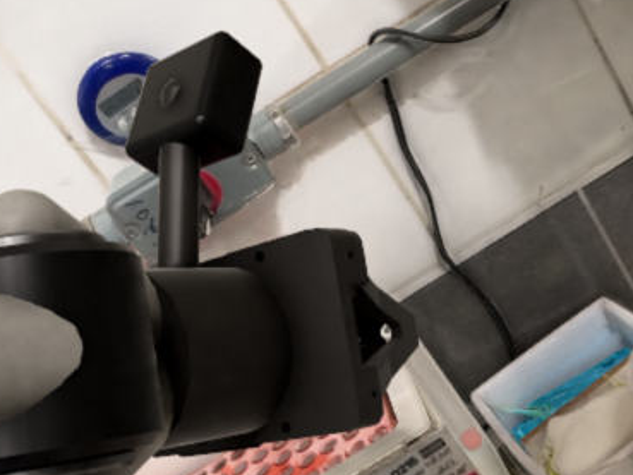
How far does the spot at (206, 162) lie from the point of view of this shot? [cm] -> around 35.0 centimetres
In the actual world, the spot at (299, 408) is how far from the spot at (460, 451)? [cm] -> around 22.9 centimetres
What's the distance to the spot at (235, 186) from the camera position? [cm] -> around 60.4 centimetres
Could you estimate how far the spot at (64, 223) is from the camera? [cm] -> around 25.6 centimetres
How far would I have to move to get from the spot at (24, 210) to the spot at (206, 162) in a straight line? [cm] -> around 10.9 centimetres
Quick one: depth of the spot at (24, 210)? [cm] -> around 24.9 centimetres
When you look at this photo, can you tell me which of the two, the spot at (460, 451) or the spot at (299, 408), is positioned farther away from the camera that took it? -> the spot at (460, 451)
